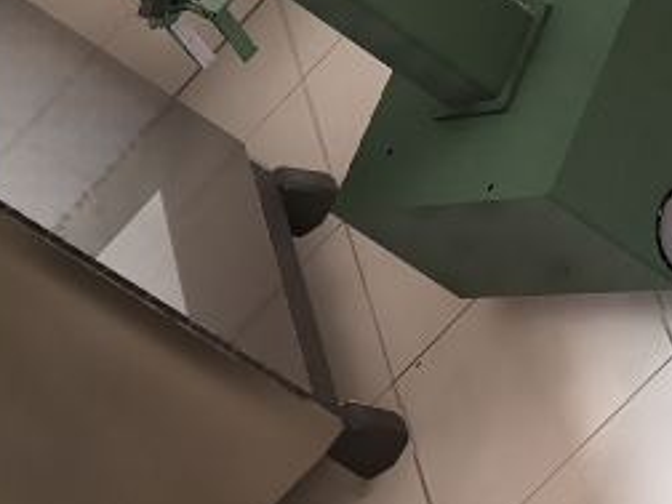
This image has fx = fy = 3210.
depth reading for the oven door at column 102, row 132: 16.4 feet.
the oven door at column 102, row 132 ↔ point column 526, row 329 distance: 2.5 feet.
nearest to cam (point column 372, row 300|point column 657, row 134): Point column 657, row 134.
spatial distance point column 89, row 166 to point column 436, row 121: 1.9 feet.
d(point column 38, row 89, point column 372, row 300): 2.2 feet.
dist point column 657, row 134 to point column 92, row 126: 3.3 feet.
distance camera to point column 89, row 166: 15.9 feet.
